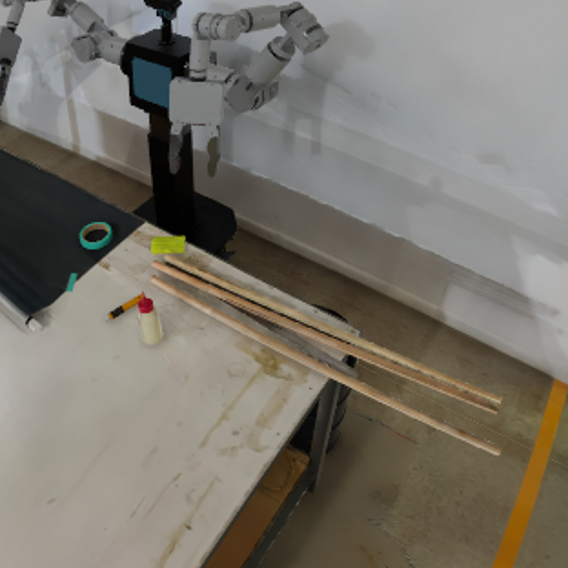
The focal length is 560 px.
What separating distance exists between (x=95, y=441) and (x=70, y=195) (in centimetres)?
86.5

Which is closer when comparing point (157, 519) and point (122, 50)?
point (157, 519)

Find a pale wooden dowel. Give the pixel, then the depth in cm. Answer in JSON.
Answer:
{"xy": [290, 312], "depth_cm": 137.3}

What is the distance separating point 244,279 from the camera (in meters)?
1.469

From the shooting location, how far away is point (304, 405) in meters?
1.219

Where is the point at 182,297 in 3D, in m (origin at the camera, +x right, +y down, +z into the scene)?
(-0.256, 0.032, 1.394)

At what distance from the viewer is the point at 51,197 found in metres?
1.673

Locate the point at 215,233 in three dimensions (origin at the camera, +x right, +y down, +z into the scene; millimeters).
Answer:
(-324, -236, 2616)

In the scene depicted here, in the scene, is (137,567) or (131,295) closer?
(137,567)

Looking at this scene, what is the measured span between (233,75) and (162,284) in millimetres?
873

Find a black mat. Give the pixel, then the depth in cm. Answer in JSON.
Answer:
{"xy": [20, 255], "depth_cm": 149.6}

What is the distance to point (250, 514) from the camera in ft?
5.778

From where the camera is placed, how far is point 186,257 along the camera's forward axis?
1.514 metres

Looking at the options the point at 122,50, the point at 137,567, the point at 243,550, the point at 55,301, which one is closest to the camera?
the point at 137,567

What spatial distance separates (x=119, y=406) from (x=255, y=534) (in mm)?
804

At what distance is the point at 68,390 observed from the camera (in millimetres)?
1213

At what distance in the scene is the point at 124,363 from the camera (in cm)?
127.2

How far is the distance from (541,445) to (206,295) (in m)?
1.679

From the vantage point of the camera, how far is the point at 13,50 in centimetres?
195.7
